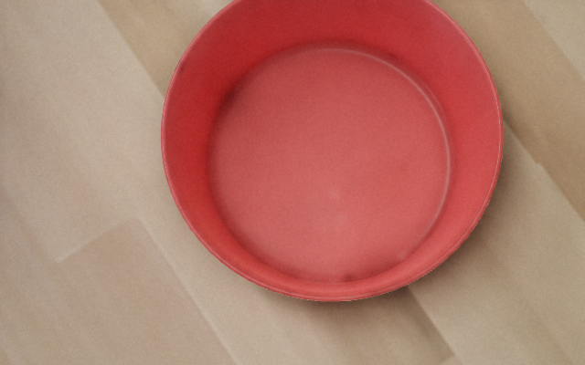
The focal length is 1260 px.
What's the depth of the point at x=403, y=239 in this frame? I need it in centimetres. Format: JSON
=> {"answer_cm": 47.0}
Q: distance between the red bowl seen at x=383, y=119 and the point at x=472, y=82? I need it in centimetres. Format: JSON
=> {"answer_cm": 4.4}
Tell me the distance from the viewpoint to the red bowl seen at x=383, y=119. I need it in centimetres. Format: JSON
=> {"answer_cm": 48.0}
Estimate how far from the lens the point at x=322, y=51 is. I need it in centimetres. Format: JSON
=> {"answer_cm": 48.7}
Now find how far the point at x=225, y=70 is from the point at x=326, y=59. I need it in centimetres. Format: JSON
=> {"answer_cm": 4.1}
